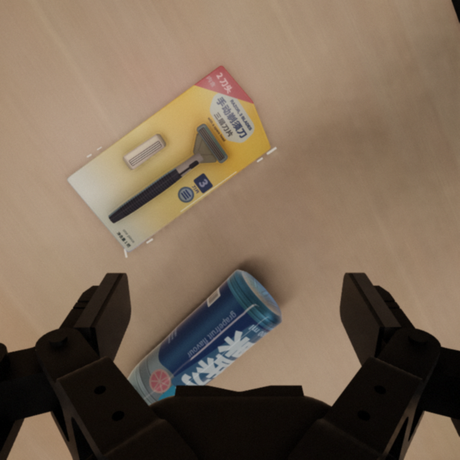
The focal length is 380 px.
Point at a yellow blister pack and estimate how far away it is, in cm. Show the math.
Pixel: (210, 141)
Edges: (97, 217), (252, 100)
Span in pixels = √((252 − 97)² + (217 − 100)²) = 194 px
Actual span ≈ 18.8 cm
Distance from the camera = focal length × actual span ÷ span in pixels = 380 × 18.8 ÷ 194 = 36.8 cm
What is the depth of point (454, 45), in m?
0.366
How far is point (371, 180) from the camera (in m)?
0.392
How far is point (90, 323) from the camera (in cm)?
11.6
